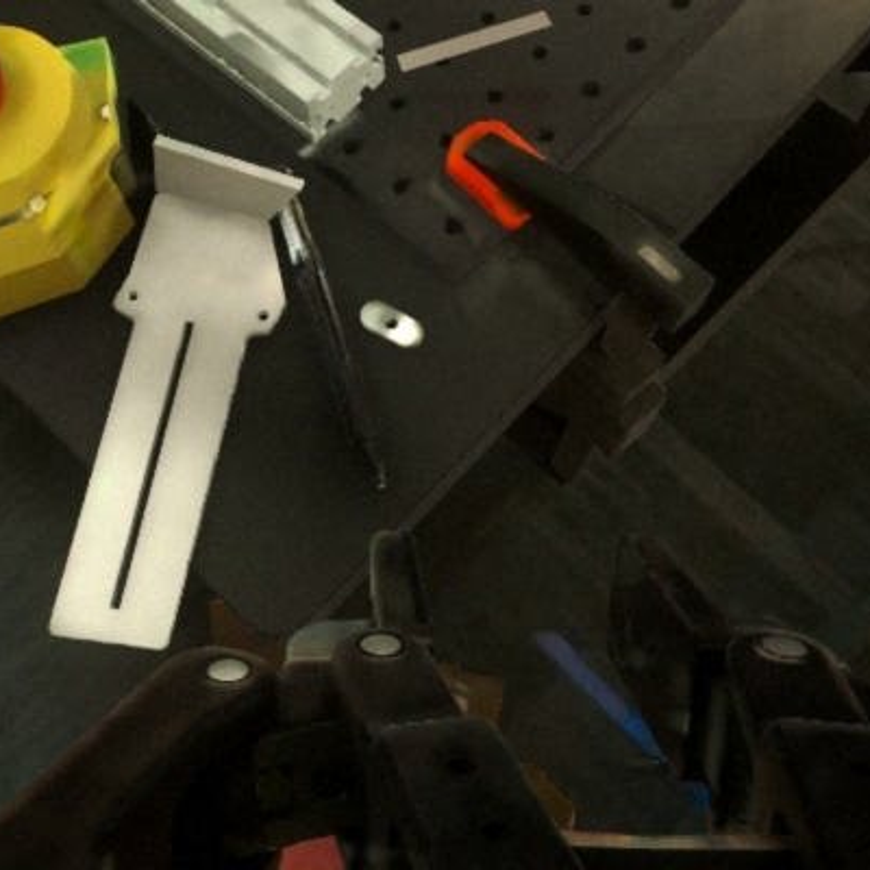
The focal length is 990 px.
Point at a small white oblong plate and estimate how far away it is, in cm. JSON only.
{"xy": [405, 333], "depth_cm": 35.1}
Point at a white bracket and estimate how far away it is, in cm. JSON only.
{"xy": [205, 240], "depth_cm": 37.2}
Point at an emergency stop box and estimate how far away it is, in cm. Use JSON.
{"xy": [9, 118], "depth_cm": 32.2}
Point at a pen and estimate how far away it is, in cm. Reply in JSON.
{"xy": [329, 340], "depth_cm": 34.6}
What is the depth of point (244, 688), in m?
0.110
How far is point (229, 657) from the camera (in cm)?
11.7
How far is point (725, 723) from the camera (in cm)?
12.0
